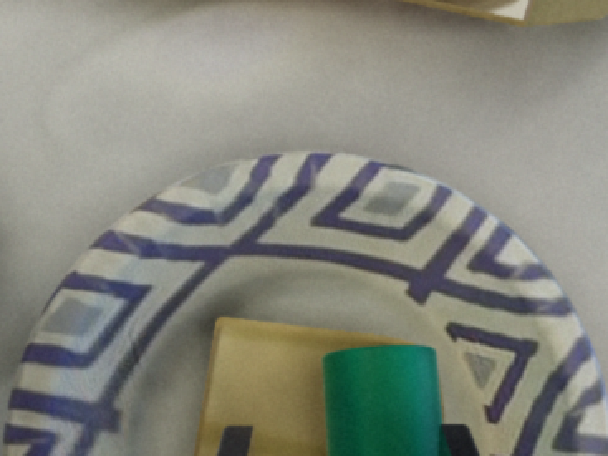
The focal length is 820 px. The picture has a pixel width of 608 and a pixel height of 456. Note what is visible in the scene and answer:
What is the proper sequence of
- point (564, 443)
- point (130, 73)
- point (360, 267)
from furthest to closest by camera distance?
point (130, 73)
point (360, 267)
point (564, 443)

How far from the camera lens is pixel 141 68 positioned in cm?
26.4

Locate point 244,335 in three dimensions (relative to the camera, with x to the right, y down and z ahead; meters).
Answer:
(-0.017, 0.031, 0.234)

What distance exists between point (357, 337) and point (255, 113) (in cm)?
7.9

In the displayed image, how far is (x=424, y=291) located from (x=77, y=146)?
0.114 metres

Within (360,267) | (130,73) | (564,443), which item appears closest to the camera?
(564,443)

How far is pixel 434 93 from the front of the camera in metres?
0.269

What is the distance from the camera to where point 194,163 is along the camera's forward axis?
0.843ft

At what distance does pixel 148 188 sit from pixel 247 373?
0.066 metres

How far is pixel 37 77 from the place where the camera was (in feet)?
0.856

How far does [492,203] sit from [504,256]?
0.048 metres

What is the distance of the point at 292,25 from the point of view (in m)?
0.272

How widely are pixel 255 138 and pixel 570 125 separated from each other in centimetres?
10.3

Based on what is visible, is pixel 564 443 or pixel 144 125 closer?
pixel 564 443

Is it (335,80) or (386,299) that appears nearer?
(386,299)

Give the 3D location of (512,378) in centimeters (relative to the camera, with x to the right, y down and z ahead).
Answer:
(5.8, 4.2, 22.5)

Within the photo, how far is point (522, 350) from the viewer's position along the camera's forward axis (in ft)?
0.722

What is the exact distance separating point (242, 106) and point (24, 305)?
0.089 m

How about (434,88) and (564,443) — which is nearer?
(564,443)

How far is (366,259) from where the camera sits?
0.784ft

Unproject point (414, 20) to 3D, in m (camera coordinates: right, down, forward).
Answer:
(0.037, -0.069, 0.276)

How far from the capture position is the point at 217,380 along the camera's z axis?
0.753 feet

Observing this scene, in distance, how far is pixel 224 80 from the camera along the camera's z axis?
10.44 inches
